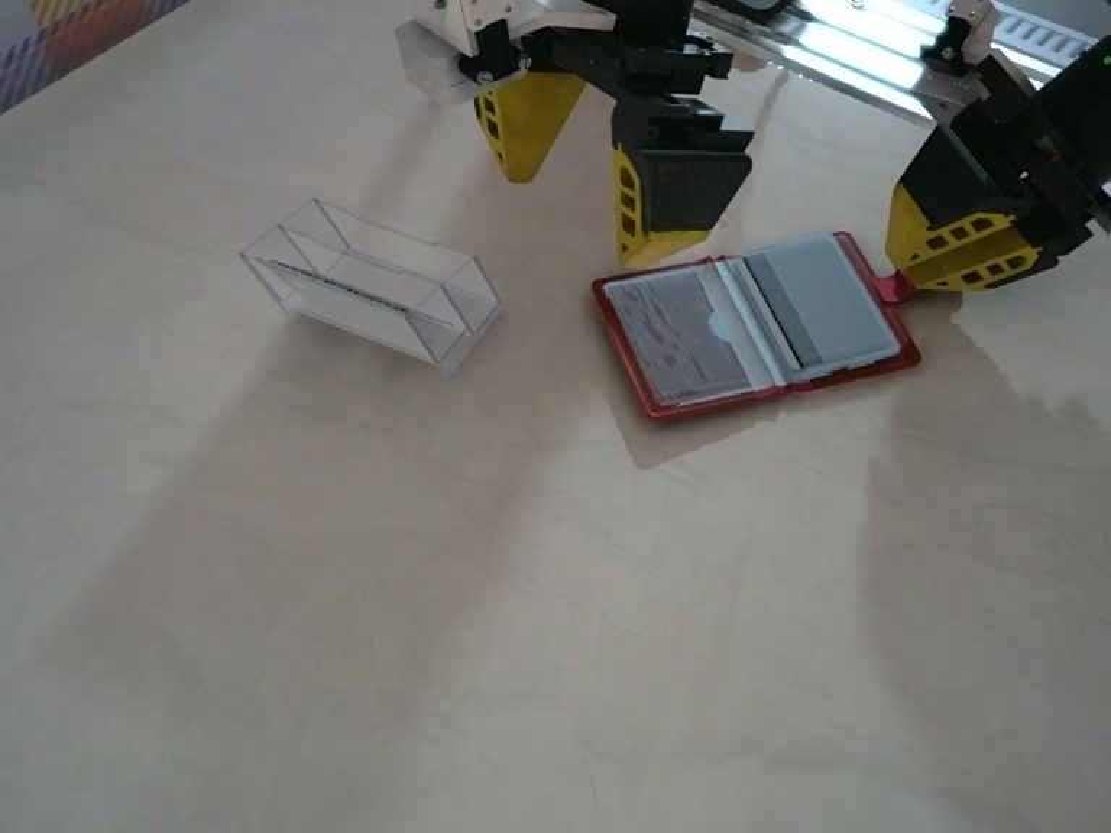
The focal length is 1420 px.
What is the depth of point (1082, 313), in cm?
73.9
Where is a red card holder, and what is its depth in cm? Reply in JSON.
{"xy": [822, 305], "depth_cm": 74.1}
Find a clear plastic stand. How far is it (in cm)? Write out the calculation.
Location: (456, 298)
Opposite edges: (259, 237), (487, 326)
Size in the image = sqrt((487 - 259)^2 + (326 - 237)^2) = 245 px
Physical size ≈ 12.6 cm
Depth = focal length * physical size / size in the image = 1420 * 12.6 / 245 = 73.0 cm
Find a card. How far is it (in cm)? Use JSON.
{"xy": [758, 297], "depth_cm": 74.9}
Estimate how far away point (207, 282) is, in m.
0.793
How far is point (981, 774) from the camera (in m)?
0.577
